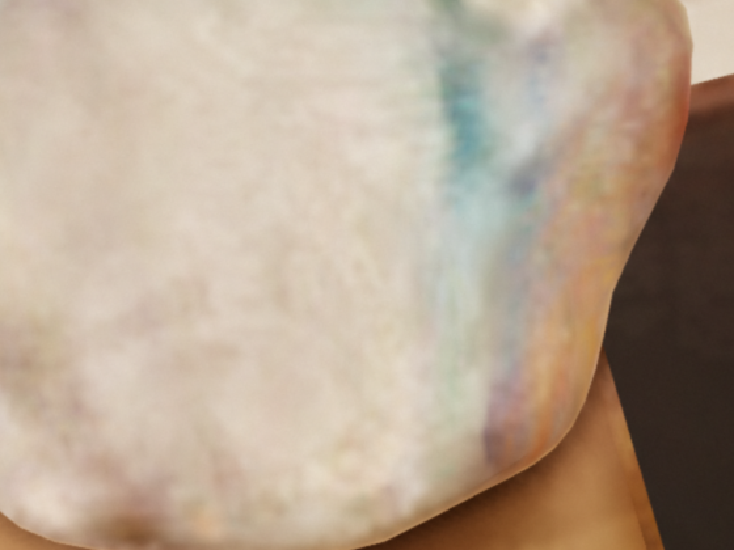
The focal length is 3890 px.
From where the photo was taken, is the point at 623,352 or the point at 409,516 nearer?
the point at 409,516

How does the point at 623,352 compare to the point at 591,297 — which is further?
the point at 623,352

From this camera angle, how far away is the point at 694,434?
1030 mm

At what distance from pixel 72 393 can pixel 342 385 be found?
40 mm

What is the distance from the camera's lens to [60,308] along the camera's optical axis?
57.6 centimetres

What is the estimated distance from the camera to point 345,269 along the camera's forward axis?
57.4 centimetres

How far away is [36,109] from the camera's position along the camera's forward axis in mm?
584

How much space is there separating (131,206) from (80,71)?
2.3 centimetres

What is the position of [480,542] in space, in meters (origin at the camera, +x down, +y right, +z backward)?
(0.040, 0.017, -0.587)

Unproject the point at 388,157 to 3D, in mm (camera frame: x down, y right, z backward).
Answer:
(-17, 3, -580)

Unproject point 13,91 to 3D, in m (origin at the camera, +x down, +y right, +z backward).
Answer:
(-0.028, -0.053, -0.585)

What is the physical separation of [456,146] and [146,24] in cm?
5.0

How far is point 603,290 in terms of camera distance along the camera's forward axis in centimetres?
58.1

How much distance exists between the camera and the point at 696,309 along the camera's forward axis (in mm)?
1039

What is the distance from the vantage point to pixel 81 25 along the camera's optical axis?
0.59m

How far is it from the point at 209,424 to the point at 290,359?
15 mm

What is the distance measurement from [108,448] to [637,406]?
47.2 centimetres

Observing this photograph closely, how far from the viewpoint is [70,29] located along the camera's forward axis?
586 millimetres

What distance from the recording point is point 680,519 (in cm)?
102.3
